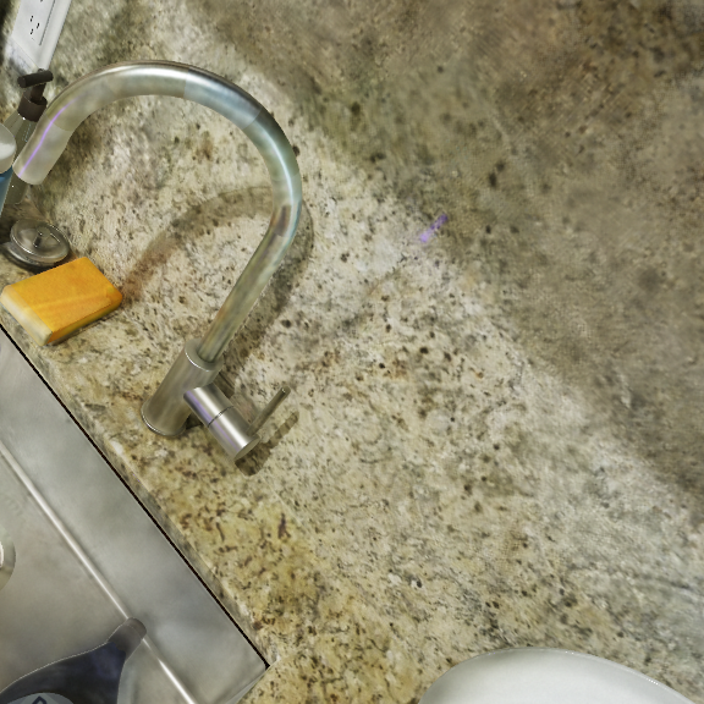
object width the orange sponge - 2.8 inches
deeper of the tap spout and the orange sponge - the orange sponge
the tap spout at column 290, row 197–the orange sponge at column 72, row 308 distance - 12.2 inches
